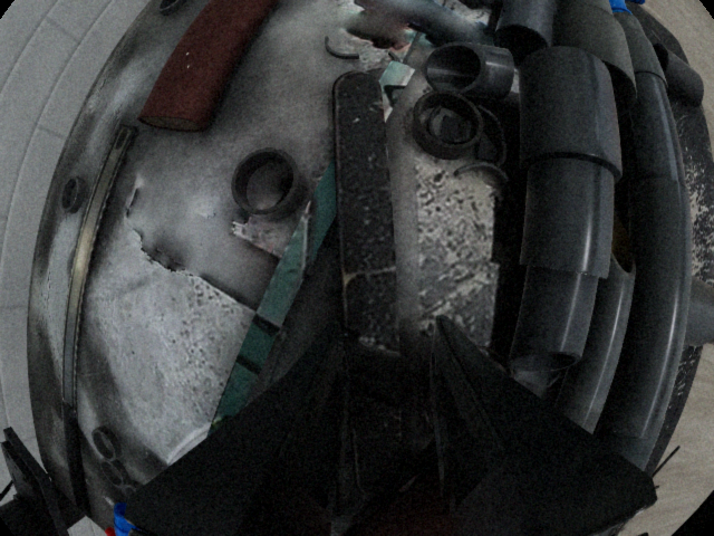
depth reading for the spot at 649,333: 3.0 inches
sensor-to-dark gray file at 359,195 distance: 4.1 inches
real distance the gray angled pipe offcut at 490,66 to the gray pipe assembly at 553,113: 1.3 inches
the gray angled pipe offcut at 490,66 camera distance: 3.5 inches
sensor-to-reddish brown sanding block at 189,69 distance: 3.9 inches
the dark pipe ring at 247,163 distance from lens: 4.2 inches
